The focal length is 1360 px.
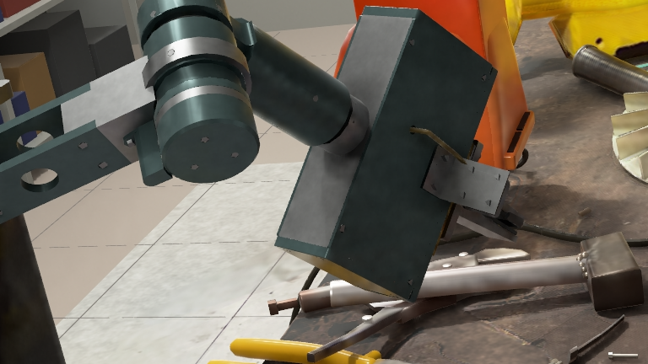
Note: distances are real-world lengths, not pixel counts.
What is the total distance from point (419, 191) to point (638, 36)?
0.77 m

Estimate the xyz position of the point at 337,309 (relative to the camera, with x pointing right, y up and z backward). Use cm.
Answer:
(1.1, -9.9, -105.2)

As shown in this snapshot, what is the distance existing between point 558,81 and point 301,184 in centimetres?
75.4

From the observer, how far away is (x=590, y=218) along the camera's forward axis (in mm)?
1123

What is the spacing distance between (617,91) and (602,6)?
5.34 inches

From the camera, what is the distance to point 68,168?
2.173 ft

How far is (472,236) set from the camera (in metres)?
1.12

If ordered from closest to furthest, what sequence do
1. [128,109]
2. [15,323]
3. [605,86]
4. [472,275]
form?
[128,109]
[472,275]
[15,323]
[605,86]

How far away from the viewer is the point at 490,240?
1119 millimetres

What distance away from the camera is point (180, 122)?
2.017 ft

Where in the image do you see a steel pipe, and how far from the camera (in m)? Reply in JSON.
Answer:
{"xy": [596, 63], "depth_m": 1.417}

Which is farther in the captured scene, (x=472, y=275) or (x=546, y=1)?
(x=546, y=1)

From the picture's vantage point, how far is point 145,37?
2.187 feet

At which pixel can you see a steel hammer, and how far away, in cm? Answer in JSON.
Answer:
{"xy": [611, 285], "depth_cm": 95.8}

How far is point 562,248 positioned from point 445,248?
0.10 meters

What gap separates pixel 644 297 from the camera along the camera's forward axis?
38.51 inches

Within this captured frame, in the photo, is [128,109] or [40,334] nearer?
[128,109]

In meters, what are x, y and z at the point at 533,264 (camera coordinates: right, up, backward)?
(0.152, -0.060, -0.990)

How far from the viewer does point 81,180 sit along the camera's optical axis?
672 millimetres
